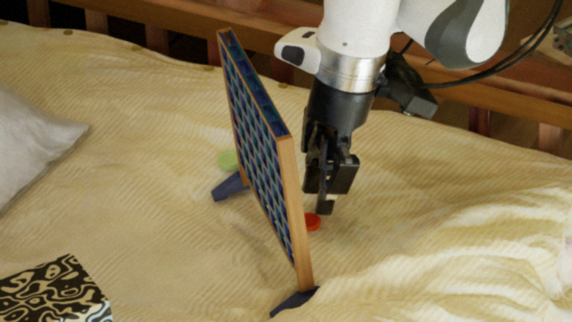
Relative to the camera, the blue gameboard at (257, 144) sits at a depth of 2.44 m.
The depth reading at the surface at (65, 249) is 2.52 m.
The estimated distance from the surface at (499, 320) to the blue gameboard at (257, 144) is 0.36 m.
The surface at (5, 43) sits 2.95 m from the camera.
